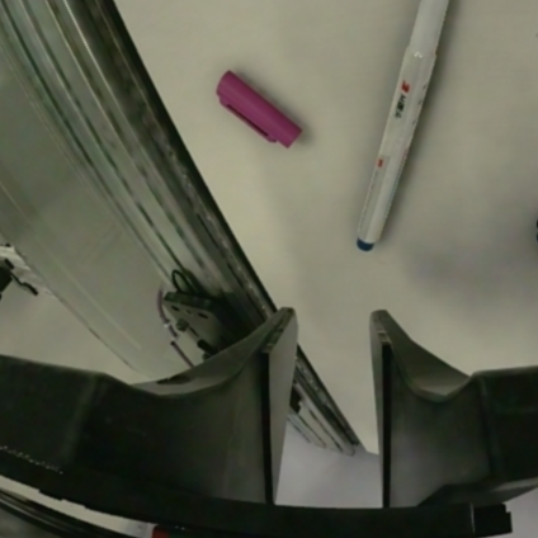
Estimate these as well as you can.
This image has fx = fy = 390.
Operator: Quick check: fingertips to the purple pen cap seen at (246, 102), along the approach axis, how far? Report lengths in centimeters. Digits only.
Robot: 6.3
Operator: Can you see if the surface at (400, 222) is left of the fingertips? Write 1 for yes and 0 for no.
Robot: 0
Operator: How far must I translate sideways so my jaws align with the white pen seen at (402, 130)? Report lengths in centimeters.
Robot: right: 2.3
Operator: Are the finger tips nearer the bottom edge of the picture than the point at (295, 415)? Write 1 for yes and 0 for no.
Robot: 0
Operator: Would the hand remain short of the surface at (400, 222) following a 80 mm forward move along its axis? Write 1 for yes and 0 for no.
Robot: 0
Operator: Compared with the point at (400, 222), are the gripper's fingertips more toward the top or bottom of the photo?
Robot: bottom
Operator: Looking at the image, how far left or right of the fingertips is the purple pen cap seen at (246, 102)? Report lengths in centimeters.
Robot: left: 3.8
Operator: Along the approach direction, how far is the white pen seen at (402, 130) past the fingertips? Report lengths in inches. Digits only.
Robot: 1.6
